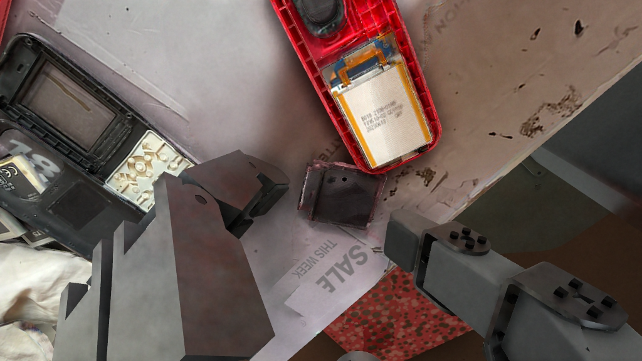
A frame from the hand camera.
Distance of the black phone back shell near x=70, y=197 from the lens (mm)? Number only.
185
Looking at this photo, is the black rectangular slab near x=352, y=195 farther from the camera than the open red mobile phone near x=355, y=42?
Yes.
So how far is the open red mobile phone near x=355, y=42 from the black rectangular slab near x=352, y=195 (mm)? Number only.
79
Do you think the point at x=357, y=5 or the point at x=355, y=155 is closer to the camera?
point at x=357, y=5
